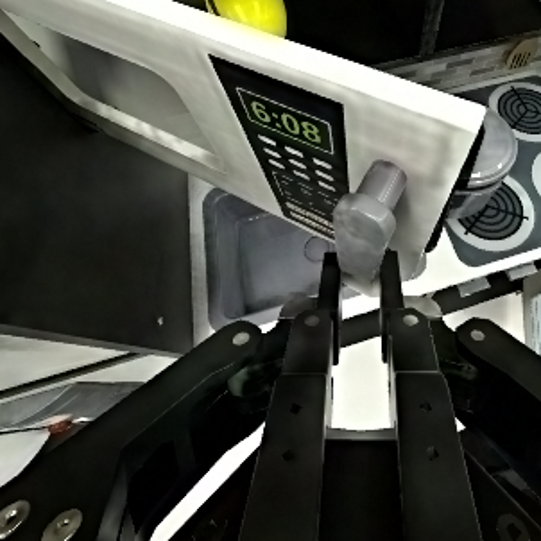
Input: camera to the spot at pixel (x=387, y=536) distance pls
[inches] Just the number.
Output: 2.8
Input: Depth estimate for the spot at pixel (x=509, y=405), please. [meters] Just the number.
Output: 0.098
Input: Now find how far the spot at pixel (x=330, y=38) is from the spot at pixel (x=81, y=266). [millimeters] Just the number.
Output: 259
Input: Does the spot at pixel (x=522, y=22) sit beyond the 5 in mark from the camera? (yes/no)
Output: Yes.
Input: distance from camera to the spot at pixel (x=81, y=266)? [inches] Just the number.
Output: 11.4
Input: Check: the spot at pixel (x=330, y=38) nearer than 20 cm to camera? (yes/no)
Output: No.
